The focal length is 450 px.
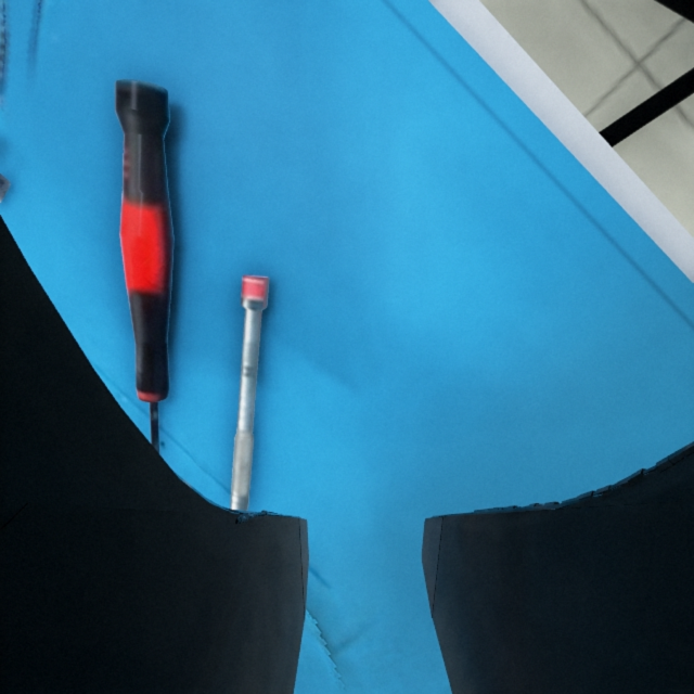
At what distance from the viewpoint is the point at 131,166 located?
14.0cm

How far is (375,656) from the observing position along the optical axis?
0.604ft

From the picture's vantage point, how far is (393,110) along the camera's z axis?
145mm

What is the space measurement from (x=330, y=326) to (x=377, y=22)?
9.8 centimetres

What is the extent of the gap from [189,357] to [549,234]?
134 mm

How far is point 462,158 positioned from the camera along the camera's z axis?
0.145m

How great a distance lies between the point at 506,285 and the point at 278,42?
0.109 m

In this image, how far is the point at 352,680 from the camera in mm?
188

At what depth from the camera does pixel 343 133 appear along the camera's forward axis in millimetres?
148

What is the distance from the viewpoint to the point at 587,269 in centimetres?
14.8

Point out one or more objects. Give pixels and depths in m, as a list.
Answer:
- small silver screwdriver (249, 284): 0.151 m

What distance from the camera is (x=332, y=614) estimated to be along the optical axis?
7.19 inches

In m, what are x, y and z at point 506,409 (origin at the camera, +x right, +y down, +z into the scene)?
(0.057, 0.022, 0.159)

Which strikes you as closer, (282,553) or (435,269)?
(282,553)

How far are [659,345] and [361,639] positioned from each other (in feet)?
0.523

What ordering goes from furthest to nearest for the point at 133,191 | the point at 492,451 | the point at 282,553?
the point at 492,451 → the point at 133,191 → the point at 282,553

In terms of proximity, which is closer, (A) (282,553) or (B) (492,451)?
(A) (282,553)

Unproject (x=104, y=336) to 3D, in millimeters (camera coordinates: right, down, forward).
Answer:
(-92, -4, 170)
